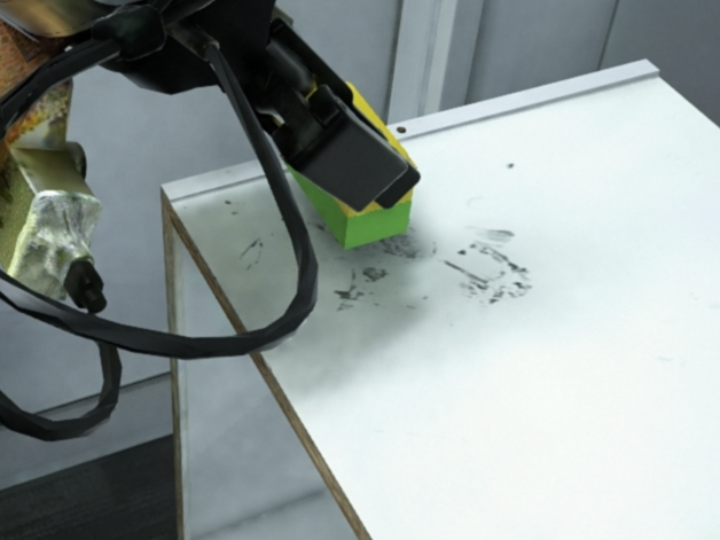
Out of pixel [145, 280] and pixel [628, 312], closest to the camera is pixel [628, 312].
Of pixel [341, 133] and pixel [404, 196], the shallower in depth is pixel [341, 133].
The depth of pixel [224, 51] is 38.4cm.
